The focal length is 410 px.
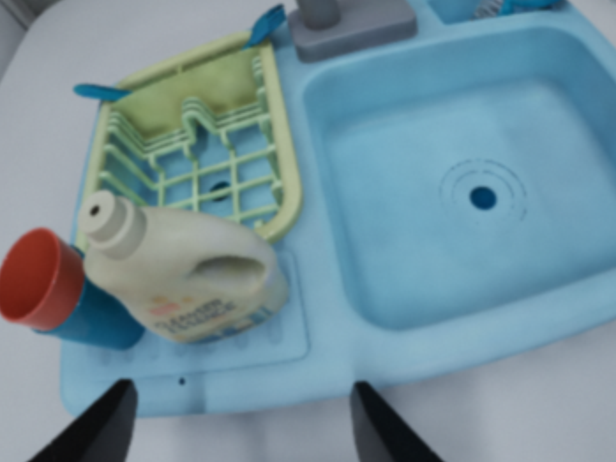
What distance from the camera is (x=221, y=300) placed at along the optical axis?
0.461 ft

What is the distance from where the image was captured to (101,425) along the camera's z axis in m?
0.09

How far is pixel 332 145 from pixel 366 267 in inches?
3.74

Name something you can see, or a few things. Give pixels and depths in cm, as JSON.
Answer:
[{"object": "yellow green dish rack", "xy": [232, 90], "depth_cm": 28.6}, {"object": "blue utensil", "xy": [507, 6], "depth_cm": 23.4}, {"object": "red tumbler", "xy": [30, 286], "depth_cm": 14.9}]

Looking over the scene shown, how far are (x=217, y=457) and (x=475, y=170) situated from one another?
25.9 centimetres

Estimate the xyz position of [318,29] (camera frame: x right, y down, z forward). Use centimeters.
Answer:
(0.9, -12.9, 23.9)

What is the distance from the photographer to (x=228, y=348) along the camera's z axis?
0.17m

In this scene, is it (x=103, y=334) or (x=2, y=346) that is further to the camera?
(x=2, y=346)

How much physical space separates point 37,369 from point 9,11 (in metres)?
0.88

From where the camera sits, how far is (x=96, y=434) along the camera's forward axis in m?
0.08

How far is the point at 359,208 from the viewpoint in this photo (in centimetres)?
25.7

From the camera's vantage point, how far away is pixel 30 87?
567 millimetres

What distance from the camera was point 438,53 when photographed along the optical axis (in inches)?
9.55

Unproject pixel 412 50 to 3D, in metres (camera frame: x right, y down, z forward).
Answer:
(0.069, -0.116, 0.239)

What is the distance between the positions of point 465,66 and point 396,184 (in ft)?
0.32

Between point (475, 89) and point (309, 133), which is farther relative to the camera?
point (475, 89)

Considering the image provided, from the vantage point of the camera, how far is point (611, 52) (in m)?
0.20
